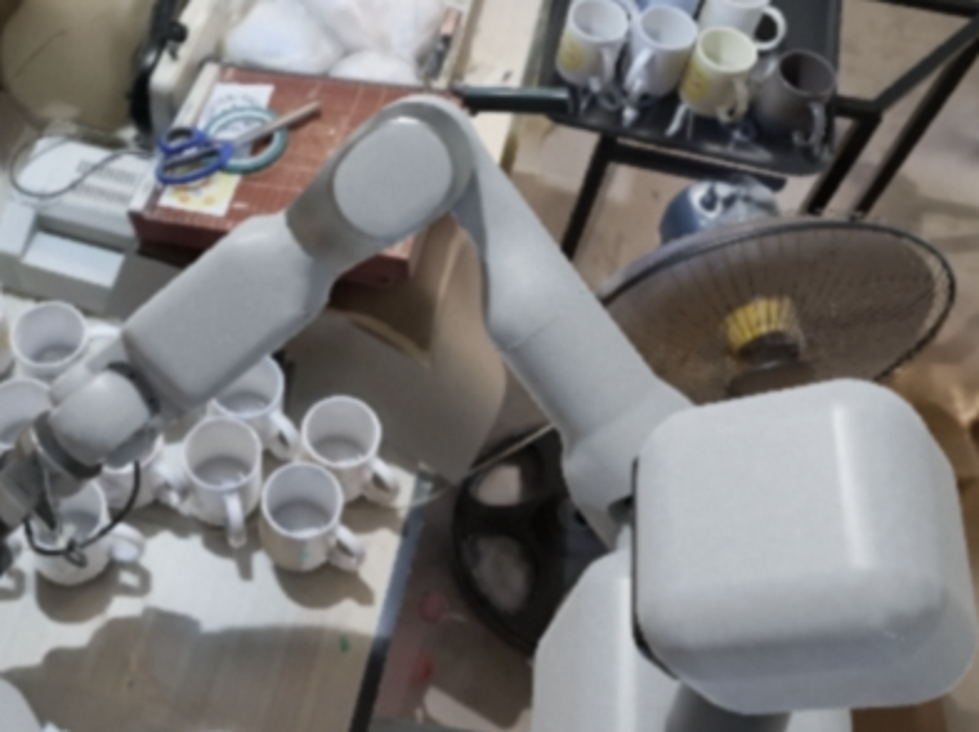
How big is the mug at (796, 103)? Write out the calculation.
Actual size ≈ 12.4 cm
Endpoints: (779, 138), (820, 57)
Size in pixels = √((820 − 779)² + (138 − 57)²) = 91 px
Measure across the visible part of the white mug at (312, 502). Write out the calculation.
Actual size ≈ 11.3 cm
Endpoints: (312, 463), (312, 567)
Size in pixels = 567 − 463 = 104 px
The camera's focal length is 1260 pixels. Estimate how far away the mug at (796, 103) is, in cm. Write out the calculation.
Depth = focal length × actual size ÷ size in pixels = 1260 × 12.4 ÷ 91 = 171.7 cm
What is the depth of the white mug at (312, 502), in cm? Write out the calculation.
Depth = focal length × actual size ÷ size in pixels = 1260 × 11.3 ÷ 104 = 136.9 cm
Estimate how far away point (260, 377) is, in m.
1.436
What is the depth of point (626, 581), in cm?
90.4
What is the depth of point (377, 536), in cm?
139.0
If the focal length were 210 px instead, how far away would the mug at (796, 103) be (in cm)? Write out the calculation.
Depth = focal length × actual size ÷ size in pixels = 210 × 12.4 ÷ 91 = 28.6 cm
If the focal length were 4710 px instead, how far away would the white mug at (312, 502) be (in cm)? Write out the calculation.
Depth = focal length × actual size ÷ size in pixels = 4710 × 11.3 ÷ 104 = 511.8 cm
